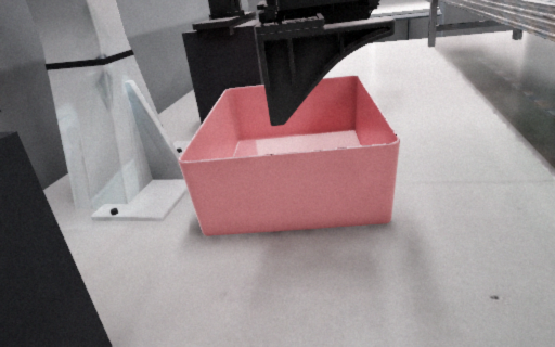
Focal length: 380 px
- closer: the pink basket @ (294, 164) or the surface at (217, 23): the pink basket @ (294, 164)
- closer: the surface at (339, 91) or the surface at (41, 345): the surface at (41, 345)
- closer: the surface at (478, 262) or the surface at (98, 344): the surface at (98, 344)
